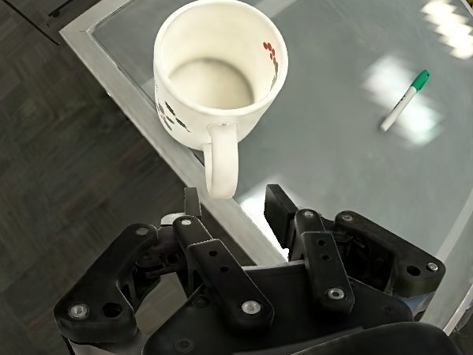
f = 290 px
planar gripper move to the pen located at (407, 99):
right 9.7 in / up 2.2 in
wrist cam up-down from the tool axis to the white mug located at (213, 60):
up 3.2 in
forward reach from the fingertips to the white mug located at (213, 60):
5.5 in
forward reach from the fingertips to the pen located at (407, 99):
4.9 in
